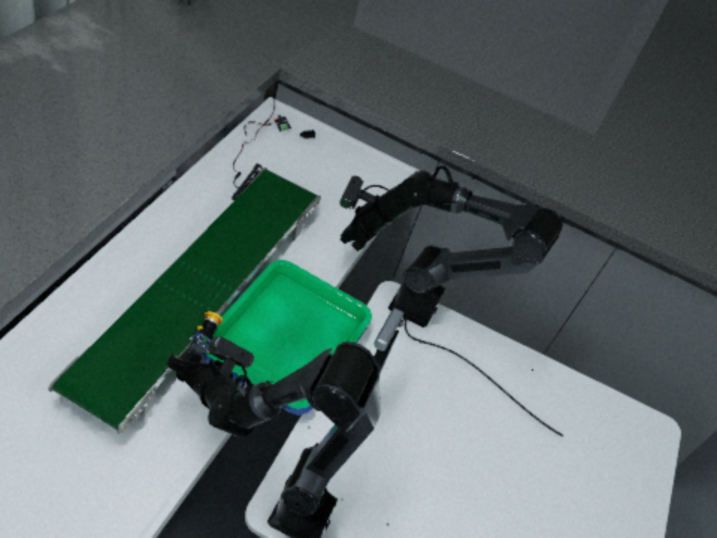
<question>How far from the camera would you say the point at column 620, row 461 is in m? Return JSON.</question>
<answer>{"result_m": 1.65}</answer>
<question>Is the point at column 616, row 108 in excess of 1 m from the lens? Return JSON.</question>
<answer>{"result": true}</answer>
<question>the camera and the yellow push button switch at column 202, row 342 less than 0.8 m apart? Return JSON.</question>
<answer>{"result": false}</answer>
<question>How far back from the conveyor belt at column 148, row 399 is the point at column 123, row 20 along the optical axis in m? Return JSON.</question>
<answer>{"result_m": 0.69}</answer>
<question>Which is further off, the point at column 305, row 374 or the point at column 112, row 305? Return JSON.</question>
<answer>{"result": "point at column 112, row 305"}</answer>
